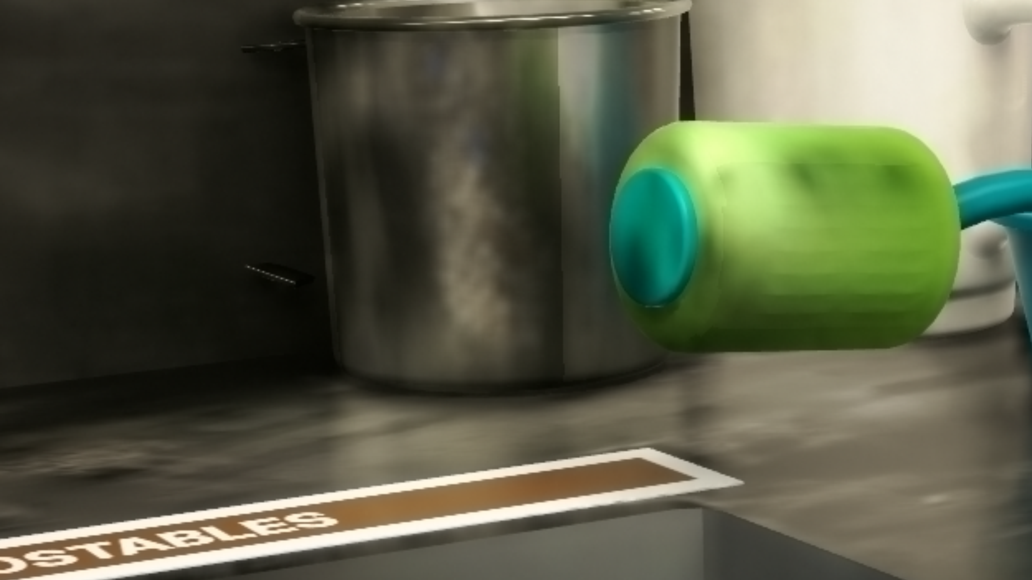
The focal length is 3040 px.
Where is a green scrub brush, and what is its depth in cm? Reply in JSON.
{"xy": [859, 218], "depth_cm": 50.4}
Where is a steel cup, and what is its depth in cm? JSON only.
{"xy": [449, 128], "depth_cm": 61.0}
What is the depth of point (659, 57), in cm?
62.7
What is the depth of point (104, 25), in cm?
64.9
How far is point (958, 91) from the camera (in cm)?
65.5
